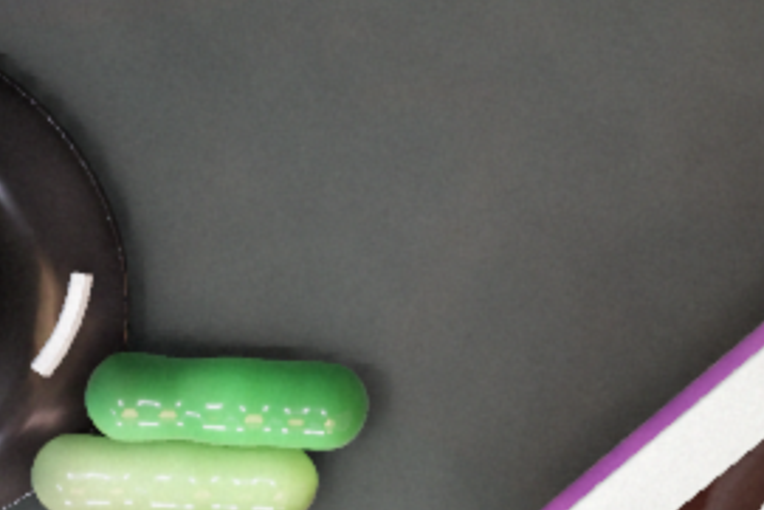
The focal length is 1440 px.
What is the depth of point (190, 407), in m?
0.30
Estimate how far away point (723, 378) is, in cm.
28.4
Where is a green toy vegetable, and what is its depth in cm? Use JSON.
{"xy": [331, 390], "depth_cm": 30.7}
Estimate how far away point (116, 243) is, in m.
0.31
